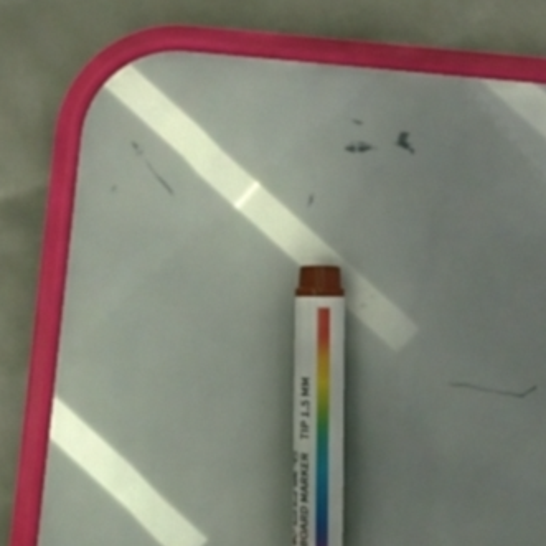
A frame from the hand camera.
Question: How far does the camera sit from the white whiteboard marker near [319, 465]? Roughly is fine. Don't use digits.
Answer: Six inches

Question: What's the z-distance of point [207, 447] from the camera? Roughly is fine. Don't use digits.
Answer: Six inches

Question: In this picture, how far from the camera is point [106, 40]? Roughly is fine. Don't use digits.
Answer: Seven inches

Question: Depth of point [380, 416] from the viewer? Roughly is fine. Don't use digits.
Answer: Six inches

